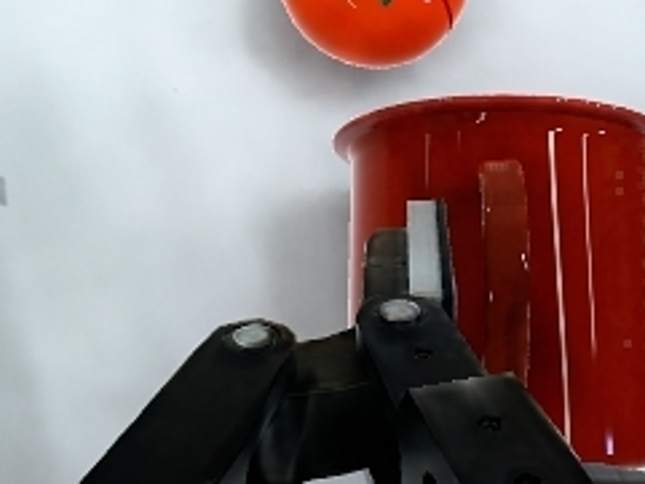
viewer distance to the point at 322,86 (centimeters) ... 29.4
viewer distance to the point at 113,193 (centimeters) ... 28.3
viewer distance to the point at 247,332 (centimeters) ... 11.6
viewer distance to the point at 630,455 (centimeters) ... 19.8
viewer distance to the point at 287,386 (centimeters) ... 11.4
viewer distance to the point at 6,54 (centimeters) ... 29.2
